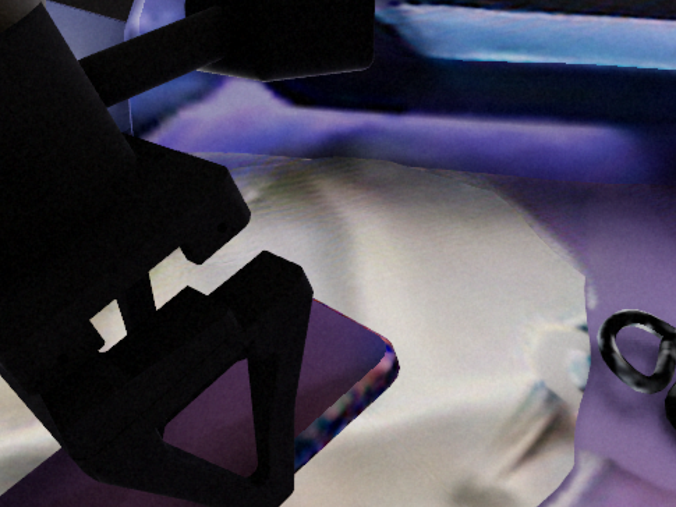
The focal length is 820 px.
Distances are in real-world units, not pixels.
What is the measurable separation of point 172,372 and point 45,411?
29 mm

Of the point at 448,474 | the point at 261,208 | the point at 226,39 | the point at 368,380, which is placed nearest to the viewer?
the point at 226,39

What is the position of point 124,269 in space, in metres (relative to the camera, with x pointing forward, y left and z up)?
(0.170, 0.045, -0.003)

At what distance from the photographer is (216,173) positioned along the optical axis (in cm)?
18.4

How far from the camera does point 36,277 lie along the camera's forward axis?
178 millimetres

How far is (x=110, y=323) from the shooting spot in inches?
17.13

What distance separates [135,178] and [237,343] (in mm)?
49

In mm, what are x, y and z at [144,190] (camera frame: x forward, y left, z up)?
(192, 46, 15)

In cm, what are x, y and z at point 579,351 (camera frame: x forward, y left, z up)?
(47.4, -13.5, -5.5)

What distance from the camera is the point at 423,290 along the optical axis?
0.500m

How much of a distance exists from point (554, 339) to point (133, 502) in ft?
0.995

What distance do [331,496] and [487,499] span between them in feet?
0.246

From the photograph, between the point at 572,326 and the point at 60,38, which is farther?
the point at 572,326

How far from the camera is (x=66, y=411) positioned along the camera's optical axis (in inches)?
6.53

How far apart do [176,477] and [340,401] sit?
0.218 feet

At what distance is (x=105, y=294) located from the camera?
0.168 meters

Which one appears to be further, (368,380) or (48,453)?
(48,453)

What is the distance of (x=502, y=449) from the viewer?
1.353 feet

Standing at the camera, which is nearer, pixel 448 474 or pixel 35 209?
pixel 35 209

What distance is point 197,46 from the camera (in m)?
0.216

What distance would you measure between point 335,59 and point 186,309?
8.7cm

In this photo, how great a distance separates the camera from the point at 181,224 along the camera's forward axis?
176 mm

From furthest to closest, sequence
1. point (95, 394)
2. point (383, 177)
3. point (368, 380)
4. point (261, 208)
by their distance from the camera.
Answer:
1. point (383, 177)
2. point (261, 208)
3. point (368, 380)
4. point (95, 394)
